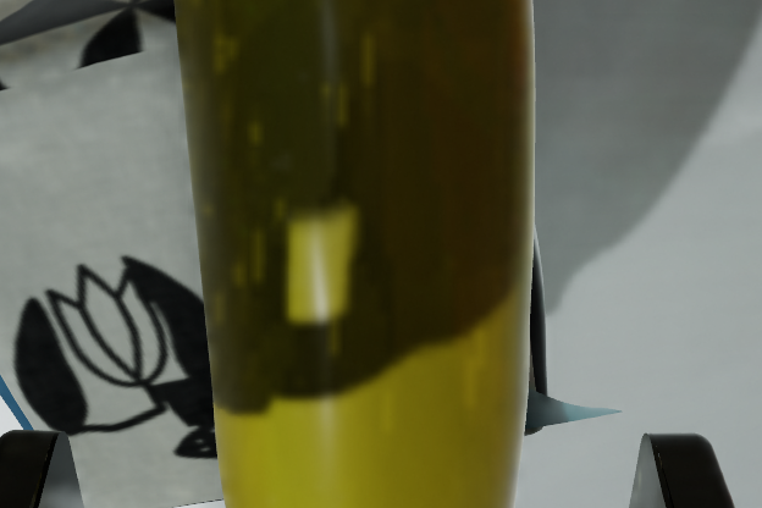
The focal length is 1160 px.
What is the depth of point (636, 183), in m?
0.24
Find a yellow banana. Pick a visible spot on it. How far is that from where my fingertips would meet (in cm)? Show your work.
Where the fingertips would meet: pixel (354, 450), depth ≈ 13.6 cm
Yellow banana: pixel (331, 384), depth ≈ 12.3 cm
Ahead = object depth - fingertip depth = 12.3 - 13.6 = -1.3 cm
Right of the fingertips ≈ -0.2 cm
Down from the fingertips ≈ -0.8 cm
Total distance = √(ahead² + right² + down²) = √((-1.3)² + (-0.2)² + (-0.8)²) = 1.5 cm
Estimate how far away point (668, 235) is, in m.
0.25
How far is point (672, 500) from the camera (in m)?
0.12
